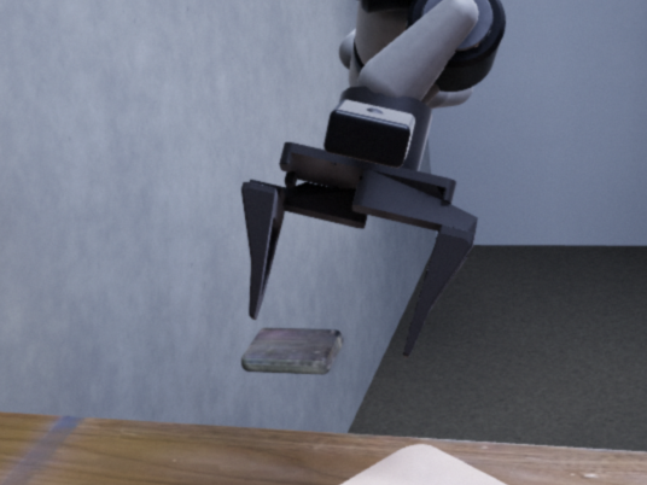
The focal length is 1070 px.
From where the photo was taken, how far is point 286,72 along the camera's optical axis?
206.3 centimetres

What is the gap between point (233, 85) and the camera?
1794 millimetres

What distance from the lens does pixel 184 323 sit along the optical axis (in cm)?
159.1

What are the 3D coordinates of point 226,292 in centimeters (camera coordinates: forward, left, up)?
(175.4, 16.0, -8.3)

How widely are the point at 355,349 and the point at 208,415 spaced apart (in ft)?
2.93

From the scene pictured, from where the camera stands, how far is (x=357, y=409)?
2548mm

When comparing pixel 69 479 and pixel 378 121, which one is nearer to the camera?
pixel 378 121

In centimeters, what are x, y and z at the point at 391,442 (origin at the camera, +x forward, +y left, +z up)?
(78.0, -4.9, -14.6)

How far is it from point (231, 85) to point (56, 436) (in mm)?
1041

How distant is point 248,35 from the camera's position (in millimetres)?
1862

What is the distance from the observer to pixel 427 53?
2.033 feet

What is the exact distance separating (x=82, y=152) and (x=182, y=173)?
300 mm

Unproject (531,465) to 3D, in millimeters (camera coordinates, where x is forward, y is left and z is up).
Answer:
(737, -142, -152)

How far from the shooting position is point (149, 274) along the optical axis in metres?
1.48

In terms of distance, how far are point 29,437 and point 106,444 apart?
0.226 feet

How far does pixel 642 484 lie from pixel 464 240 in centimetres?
23.0

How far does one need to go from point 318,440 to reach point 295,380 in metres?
1.31

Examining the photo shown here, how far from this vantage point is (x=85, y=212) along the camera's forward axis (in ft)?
4.30

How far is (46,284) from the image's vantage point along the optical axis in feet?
4.01
